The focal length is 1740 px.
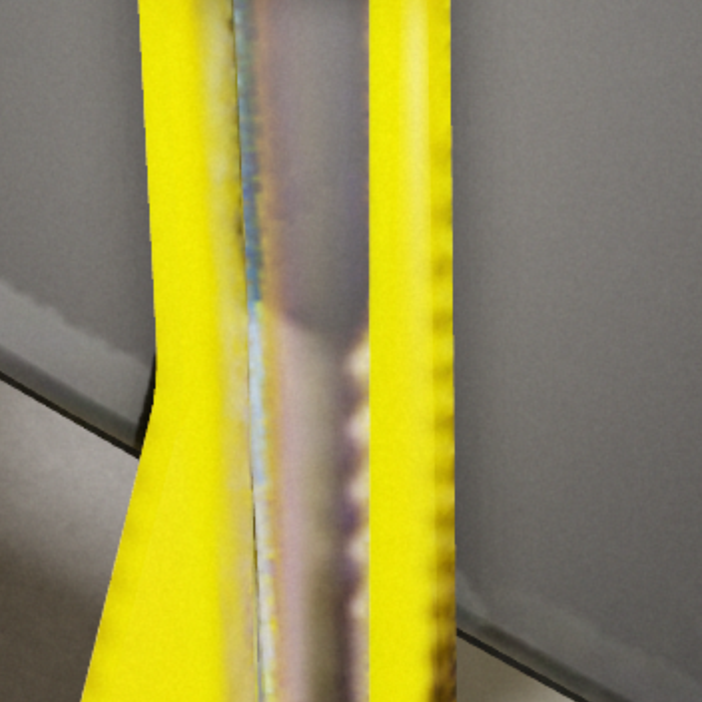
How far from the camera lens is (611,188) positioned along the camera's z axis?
129 mm

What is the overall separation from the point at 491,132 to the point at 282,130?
17mm

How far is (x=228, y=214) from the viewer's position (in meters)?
0.119

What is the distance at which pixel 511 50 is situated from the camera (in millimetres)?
124

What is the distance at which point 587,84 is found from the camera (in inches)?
4.94

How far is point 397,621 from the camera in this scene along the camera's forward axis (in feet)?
0.430

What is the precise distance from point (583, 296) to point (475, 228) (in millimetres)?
10

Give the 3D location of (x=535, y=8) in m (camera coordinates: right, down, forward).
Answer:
(0.013, -0.024, 0.123)

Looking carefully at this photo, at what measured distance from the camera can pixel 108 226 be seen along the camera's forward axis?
5.12 inches

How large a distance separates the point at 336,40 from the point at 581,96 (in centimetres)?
2.0

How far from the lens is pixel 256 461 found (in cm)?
13.0

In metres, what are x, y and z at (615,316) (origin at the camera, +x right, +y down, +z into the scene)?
(0.020, -0.003, 0.134)

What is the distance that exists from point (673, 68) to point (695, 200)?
0.010m

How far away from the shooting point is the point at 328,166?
120 mm
